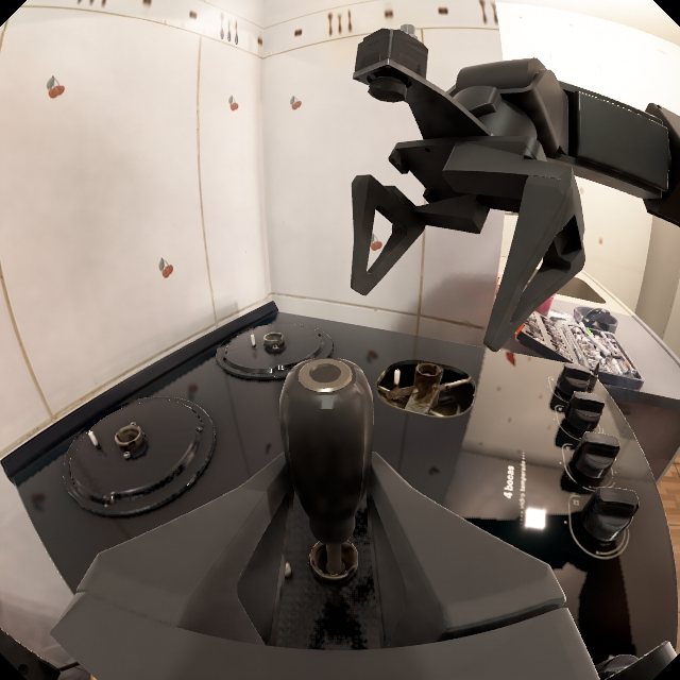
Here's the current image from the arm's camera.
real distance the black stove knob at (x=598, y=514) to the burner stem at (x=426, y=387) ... 221mm.
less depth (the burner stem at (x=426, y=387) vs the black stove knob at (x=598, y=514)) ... The black stove knob.
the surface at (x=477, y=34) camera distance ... 318mm.
